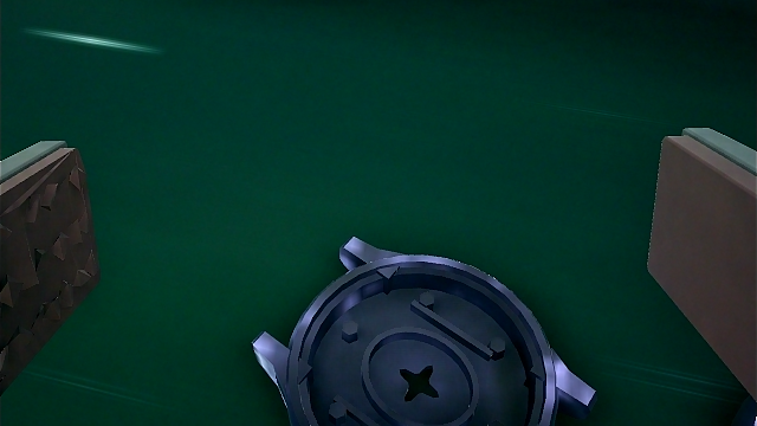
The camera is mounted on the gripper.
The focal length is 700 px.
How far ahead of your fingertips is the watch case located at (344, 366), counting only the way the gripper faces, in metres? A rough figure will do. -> 0.02
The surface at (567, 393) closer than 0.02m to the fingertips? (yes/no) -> No
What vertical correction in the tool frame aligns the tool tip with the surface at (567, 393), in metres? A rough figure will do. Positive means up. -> -0.04
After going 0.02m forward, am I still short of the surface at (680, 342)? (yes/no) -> Yes
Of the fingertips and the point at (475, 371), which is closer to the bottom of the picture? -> The point at (475, 371)
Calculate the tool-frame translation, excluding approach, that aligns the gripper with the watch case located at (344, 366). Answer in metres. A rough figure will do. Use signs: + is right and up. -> (-0.01, -0.04)
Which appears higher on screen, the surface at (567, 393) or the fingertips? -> The fingertips
